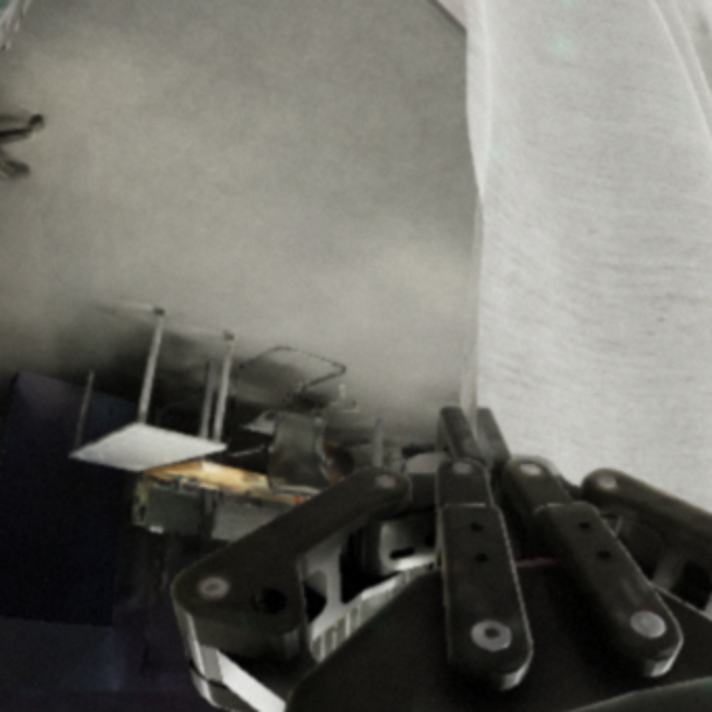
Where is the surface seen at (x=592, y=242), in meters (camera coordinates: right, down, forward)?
(0.119, -0.059, 0.269)

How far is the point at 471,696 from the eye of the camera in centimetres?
6.8

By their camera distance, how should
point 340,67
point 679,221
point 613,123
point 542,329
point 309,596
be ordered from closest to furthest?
point 309,596 → point 542,329 → point 679,221 → point 613,123 → point 340,67

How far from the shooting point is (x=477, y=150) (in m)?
0.198

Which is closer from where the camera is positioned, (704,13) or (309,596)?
(309,596)

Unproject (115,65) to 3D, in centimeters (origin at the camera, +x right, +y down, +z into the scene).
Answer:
(-78.1, -94.7, 157.4)

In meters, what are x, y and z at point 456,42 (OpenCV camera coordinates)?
(0.279, -0.919, 1.472)

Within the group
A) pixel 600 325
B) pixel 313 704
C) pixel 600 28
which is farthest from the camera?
pixel 600 28

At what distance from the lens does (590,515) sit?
0.327 ft

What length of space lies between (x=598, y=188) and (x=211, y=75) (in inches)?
66.51

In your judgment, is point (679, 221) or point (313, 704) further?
point (679, 221)

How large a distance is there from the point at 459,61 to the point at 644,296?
1.552 m

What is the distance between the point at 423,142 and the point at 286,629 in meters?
1.997

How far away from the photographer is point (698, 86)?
813 mm

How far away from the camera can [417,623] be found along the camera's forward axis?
8.2cm

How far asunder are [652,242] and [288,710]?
0.919 ft

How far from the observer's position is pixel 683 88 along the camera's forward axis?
1.041 feet

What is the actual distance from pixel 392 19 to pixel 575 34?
1.306 m

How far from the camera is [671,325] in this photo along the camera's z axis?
24.7 cm

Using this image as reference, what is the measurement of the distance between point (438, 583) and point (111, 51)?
191.5cm

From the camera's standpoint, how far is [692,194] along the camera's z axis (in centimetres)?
27.8

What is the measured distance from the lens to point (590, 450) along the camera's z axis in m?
0.222

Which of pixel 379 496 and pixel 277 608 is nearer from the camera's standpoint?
pixel 277 608
